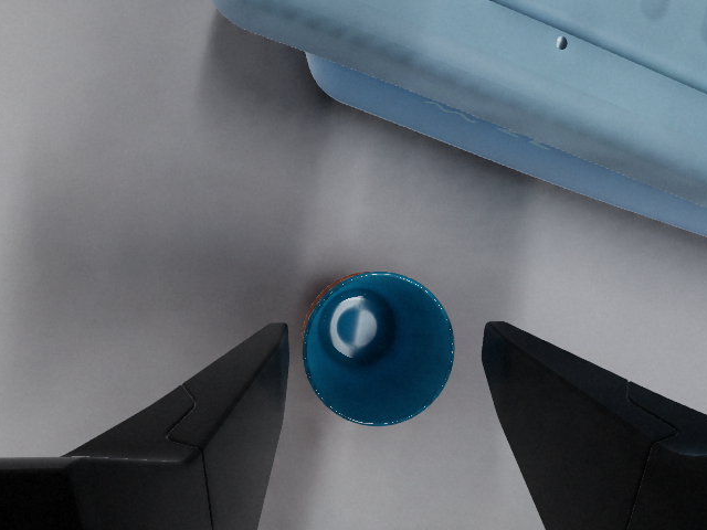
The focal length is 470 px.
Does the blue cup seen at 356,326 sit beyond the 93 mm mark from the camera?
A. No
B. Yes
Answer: B
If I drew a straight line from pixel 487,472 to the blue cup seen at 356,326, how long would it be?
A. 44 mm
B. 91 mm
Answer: B
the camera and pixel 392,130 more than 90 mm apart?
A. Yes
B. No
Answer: A
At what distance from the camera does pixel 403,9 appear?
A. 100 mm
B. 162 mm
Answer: A
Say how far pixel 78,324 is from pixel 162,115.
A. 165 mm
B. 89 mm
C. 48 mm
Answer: B
